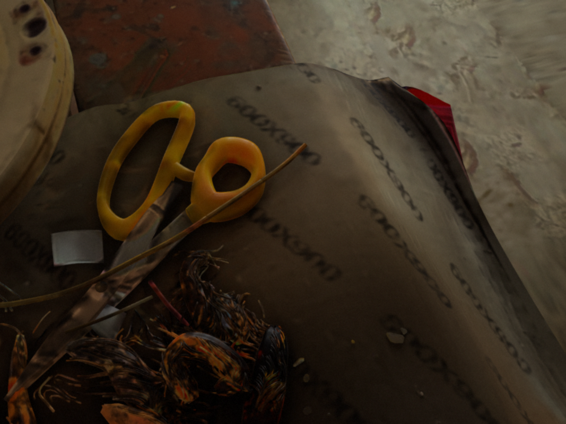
Input: The yellow handled scissors at (202, 193) — depth?
Output: 14.6 in.
Input: Which one is less deep in the scene, the spot at (131, 403) or the long thin strand at (282, 165)?
Output: The spot at (131, 403).
Input: Estimate how far from the lens the spot at (1, 71) is.
Output: 13.5 in.
Input: Estimate the camera's range to the spot at (95, 195).
Output: 15.4 in.
